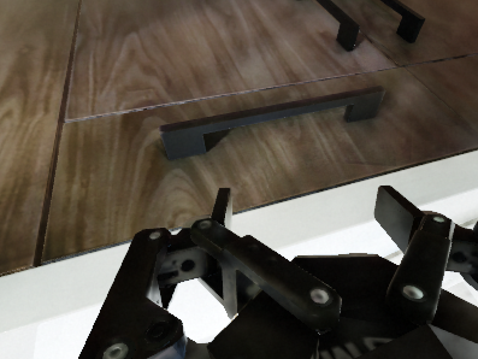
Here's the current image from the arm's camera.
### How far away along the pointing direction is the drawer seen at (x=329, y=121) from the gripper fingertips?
13.5 cm

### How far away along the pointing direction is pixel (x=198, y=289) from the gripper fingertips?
1.0 cm

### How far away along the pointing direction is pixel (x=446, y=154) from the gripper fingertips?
9.2 cm

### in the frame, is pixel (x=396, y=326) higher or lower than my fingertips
lower

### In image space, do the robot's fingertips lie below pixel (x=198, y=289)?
no

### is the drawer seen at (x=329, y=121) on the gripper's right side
yes

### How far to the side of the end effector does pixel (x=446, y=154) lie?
15.9 cm right

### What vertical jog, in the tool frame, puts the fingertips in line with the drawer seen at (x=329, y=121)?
2.0 cm up

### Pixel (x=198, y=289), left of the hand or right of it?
left

